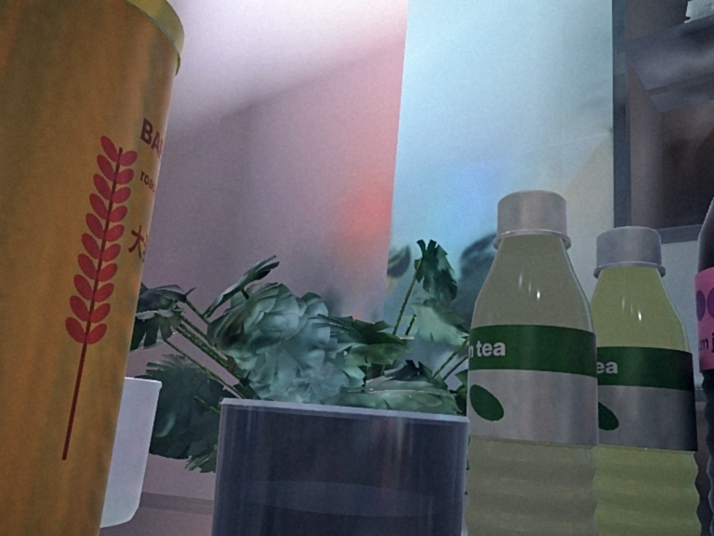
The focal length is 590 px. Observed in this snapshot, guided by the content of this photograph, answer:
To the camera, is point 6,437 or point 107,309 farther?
point 107,309

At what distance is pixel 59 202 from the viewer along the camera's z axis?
16.2 centimetres

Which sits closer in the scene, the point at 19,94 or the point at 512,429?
the point at 19,94

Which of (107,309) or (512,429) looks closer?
(107,309)

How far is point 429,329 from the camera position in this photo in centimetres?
148.3

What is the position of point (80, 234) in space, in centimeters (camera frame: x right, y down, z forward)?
(-7.7, -0.9, 16.5)

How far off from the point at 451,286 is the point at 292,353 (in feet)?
1.300

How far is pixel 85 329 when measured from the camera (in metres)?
0.164

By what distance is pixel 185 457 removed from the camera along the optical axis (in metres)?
1.074

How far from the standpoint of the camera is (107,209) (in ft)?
0.565

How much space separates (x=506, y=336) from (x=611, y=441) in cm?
7.8

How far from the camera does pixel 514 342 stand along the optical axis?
0.229 m

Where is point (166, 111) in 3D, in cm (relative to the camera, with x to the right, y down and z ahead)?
(-6.5, -5.4, 20.4)

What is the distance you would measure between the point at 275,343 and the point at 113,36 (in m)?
0.694

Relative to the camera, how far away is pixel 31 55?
0.167 metres

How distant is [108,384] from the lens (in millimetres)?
172

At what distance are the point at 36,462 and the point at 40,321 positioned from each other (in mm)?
36
